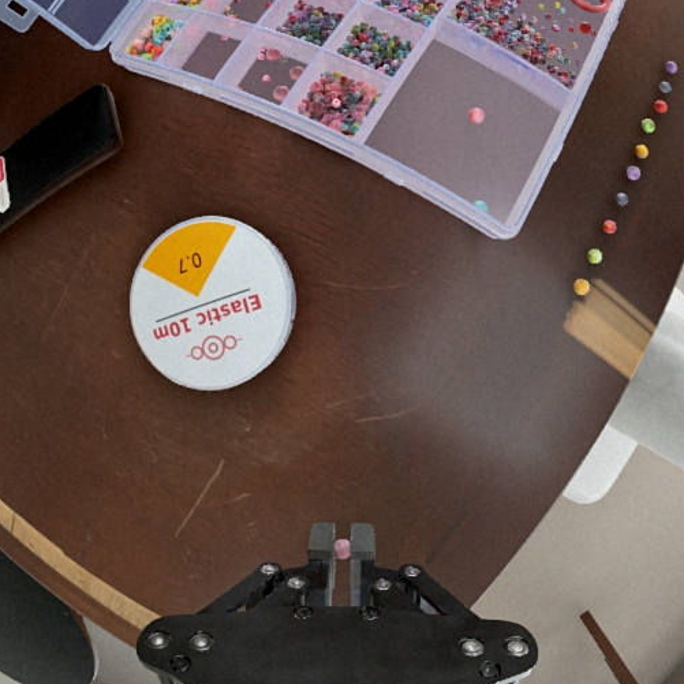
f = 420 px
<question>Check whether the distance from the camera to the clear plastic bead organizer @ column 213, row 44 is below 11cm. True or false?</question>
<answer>False.</answer>
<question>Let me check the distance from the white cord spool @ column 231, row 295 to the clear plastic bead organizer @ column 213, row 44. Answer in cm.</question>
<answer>12.0</answer>
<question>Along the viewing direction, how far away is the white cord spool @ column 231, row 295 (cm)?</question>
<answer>15.4</answer>
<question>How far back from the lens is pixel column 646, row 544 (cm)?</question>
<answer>97.0</answer>
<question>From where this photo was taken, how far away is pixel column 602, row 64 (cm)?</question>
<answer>14.9</answer>
